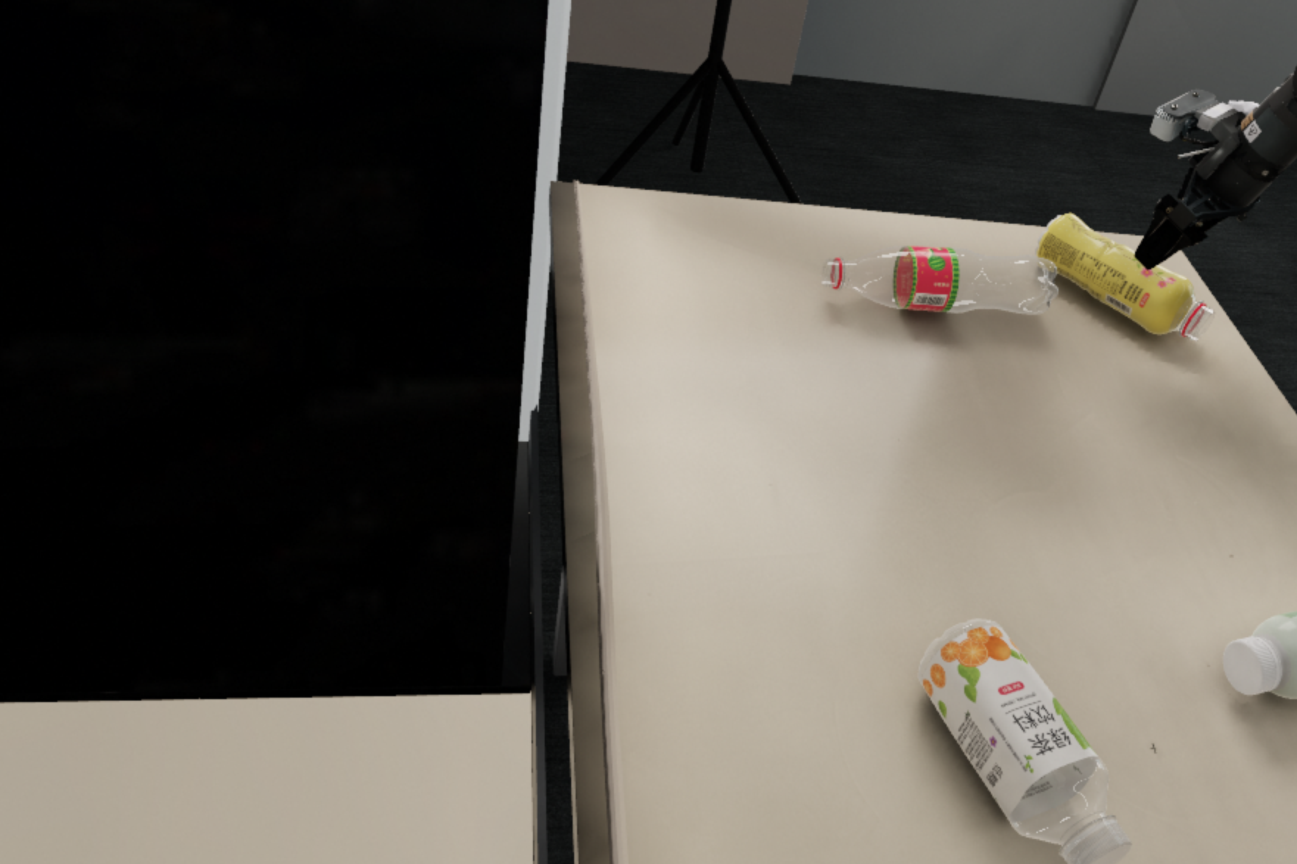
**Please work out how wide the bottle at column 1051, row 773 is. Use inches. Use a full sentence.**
The physical width of the bottle at column 1051, row 773 comes out to 2.8 in.

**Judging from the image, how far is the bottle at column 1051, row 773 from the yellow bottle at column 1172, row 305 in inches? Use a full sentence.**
The 3D distance between the bottle at column 1051, row 773 and the yellow bottle at column 1172, row 305 comes to 24.3 in.

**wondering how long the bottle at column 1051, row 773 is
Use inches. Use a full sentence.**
The real-world length of the bottle at column 1051, row 773 comes to approximately 6.1 in.

